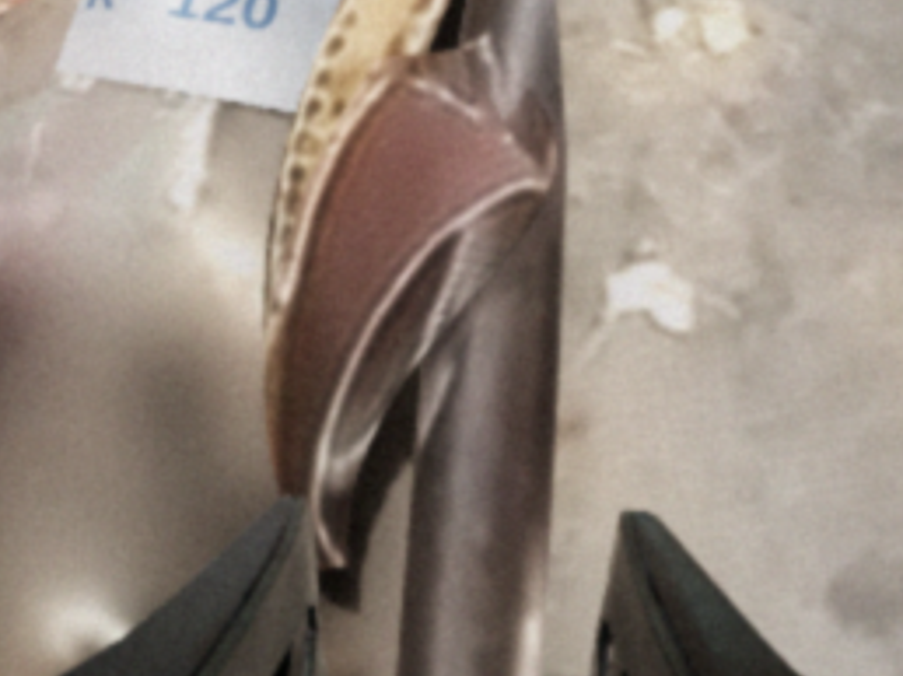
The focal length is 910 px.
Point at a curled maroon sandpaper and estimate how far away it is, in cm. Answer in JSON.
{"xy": [386, 271], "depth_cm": 15.3}
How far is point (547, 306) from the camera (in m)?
0.155
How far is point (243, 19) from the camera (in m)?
0.198
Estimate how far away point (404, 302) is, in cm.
15.1
